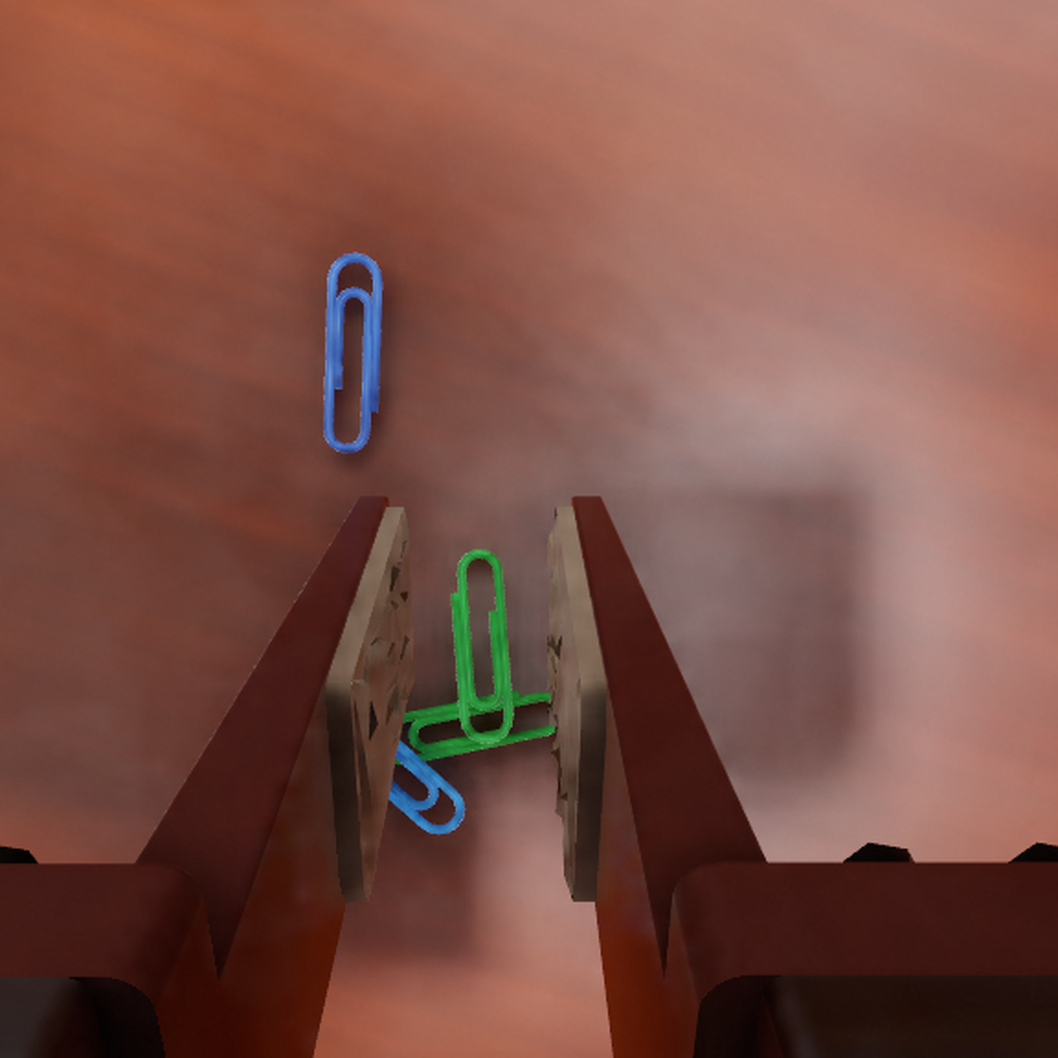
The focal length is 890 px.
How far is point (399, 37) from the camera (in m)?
0.124
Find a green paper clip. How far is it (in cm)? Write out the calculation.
Pixel: (465, 697)
Edges: (474, 549), (488, 743)
Size in pixels = √((488 − 474)² + (743 − 549)²) = 195 px
True size ≈ 2.8 cm
Distance = focal length × true size / size in pixels = 890 × 2.8 / 195 = 12.8 cm
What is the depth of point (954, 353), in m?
0.129
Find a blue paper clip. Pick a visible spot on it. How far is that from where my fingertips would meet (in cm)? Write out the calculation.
Where the fingertips would meet: at (481, 589), depth ≈ 10.8 cm
Blue paper clip: at (337, 326), depth ≈ 12.5 cm
Ahead = object depth − fingertip depth = 12.5 − 10.8 = 1.7 cm
Right of the fingertips ≈ -2.1 cm
Down from the fingertips ≈ -3.6 cm
Straight-line distance = √(ahead² + right² + down²) = √(1.7² + (-2.1)² + (-3.6)²) = 4.5 cm
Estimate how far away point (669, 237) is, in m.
0.127
